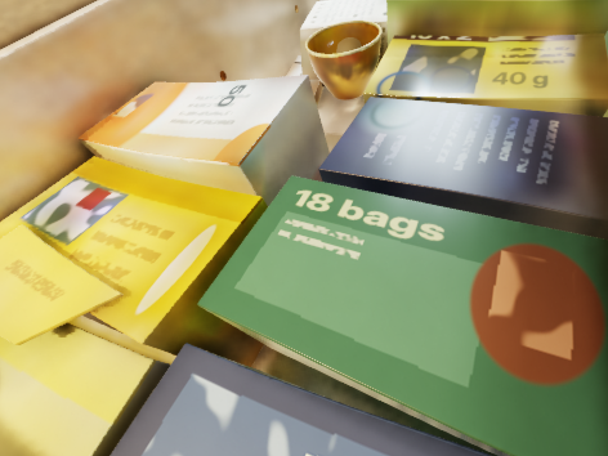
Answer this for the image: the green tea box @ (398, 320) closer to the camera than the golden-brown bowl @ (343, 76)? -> yes
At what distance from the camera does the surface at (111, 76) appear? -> 20.7 cm
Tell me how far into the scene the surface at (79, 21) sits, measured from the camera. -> 18.9 cm
